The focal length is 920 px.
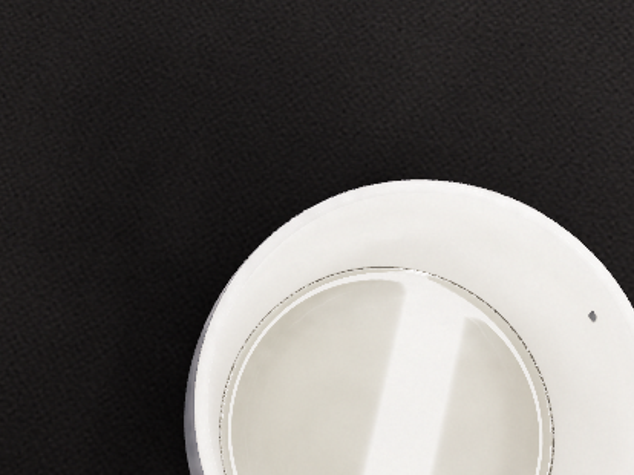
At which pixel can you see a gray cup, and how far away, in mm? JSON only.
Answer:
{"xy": [496, 412], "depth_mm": 227}

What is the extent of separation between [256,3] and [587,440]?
0.499ft

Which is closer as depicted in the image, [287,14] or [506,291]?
[506,291]

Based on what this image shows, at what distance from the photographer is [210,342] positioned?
0.155m

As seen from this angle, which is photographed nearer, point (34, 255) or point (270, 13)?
point (34, 255)

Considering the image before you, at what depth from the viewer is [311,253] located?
0.213 meters

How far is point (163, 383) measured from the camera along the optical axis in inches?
9.44

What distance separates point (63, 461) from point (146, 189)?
7.7 centimetres

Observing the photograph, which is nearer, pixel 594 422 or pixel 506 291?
pixel 594 422

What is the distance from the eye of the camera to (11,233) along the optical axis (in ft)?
0.820

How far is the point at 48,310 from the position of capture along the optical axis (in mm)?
244

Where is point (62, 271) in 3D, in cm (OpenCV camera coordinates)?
(-7.0, 0.9, 24.7)

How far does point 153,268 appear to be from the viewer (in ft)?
0.814

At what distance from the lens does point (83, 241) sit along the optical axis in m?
0.250

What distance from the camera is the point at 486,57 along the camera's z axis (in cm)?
26.7

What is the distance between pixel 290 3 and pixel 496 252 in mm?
109

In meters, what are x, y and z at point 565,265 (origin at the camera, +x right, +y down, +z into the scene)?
(0.047, 0.005, 0.175)

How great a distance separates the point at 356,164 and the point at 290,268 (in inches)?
2.08
